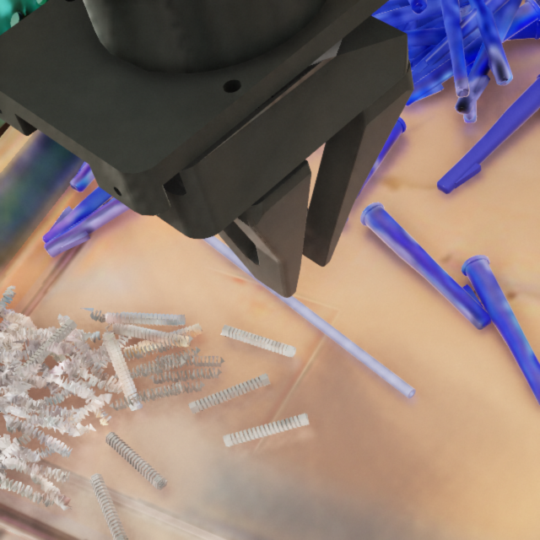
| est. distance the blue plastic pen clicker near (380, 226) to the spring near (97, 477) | 0.115 m. |
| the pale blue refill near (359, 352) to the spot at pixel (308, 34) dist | 0.120 m. |
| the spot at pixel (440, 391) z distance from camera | 0.353 m. |
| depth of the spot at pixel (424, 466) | 0.339 m. |
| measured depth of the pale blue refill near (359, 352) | 0.363 m. |
